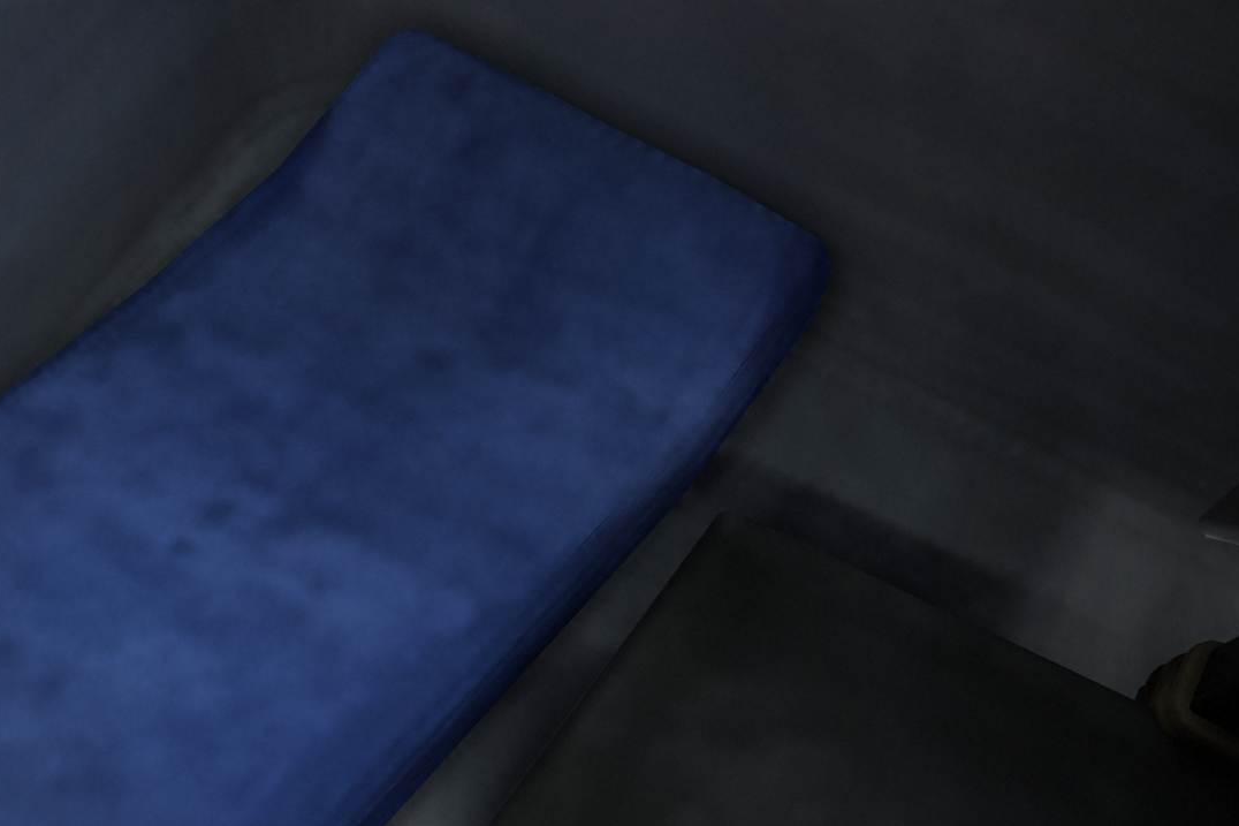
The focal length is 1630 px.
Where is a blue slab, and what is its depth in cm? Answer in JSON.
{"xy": [369, 498], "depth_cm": 16.5}
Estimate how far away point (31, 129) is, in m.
0.166
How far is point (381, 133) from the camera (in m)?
0.189
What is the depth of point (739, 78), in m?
0.186
